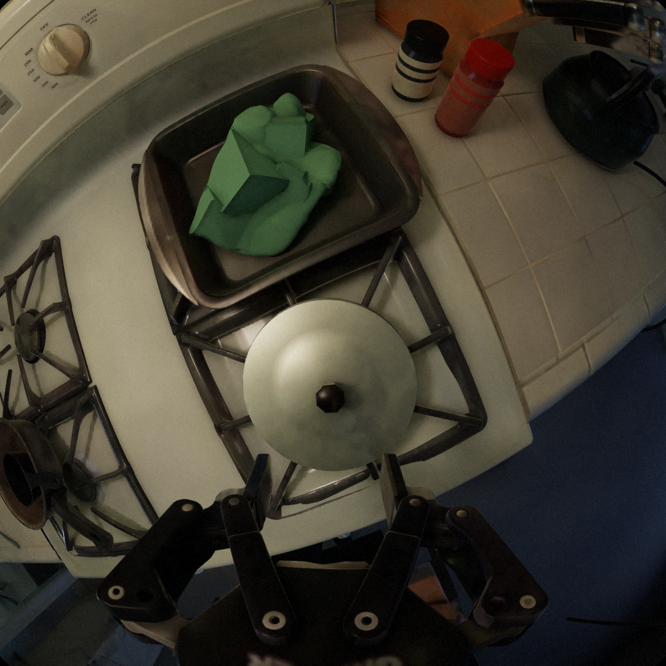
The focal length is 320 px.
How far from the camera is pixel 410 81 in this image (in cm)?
26.3

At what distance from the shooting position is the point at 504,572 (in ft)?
0.237

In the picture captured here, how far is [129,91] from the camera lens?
0.780ft

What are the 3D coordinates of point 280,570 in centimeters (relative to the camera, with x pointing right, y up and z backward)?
(-1.7, -7.6, -8.2)

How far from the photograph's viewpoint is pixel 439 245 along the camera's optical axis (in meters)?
0.309

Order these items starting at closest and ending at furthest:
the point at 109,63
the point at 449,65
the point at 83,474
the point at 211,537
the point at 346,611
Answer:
the point at 346,611, the point at 211,537, the point at 109,63, the point at 449,65, the point at 83,474

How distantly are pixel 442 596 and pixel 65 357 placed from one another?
688mm

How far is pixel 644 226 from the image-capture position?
0.985ft

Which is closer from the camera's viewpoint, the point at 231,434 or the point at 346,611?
the point at 346,611

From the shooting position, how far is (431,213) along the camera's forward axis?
0.308 metres

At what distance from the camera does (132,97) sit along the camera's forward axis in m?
0.247

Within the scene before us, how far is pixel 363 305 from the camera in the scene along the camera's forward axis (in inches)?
11.06

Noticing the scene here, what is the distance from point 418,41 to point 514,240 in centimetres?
23.0

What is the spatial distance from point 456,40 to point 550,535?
2.049 metres

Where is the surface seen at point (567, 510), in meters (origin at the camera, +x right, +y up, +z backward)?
(1.275, -0.964, -1.221)

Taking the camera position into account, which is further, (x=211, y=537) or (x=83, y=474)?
(x=83, y=474)

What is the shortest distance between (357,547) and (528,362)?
1065 mm
